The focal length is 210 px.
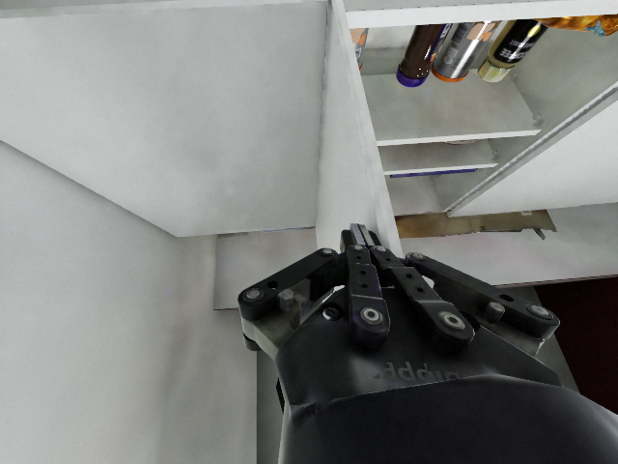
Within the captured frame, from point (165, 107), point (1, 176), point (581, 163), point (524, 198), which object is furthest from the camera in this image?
point (524, 198)

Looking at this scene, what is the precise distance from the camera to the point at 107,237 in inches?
24.06

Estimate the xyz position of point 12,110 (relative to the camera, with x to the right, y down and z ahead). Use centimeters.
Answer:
(-48.2, -19.7, 34.5)

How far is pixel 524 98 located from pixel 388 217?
76.8cm

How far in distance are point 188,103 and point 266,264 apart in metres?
1.060

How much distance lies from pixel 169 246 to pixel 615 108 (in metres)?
1.339

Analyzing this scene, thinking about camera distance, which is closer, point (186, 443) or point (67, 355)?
point (67, 355)

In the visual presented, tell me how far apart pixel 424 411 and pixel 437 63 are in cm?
61.2

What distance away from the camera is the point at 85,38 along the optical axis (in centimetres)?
26.7

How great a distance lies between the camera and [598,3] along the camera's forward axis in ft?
0.971

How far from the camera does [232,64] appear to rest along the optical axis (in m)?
0.308

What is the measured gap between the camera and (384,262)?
0.110 metres

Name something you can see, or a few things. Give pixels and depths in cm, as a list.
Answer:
- dark brown jar [424, 43]: 38.9 cm
- brown flat panel [435, 222]: 95.1 cm
- cupboard door [591, 141]: 53.8 cm

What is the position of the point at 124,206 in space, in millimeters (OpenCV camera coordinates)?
(-562, -78, 646)

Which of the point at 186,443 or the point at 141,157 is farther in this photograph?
the point at 186,443

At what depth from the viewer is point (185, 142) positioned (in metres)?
0.435

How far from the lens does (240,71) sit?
31.7cm

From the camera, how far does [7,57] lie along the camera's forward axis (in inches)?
10.97
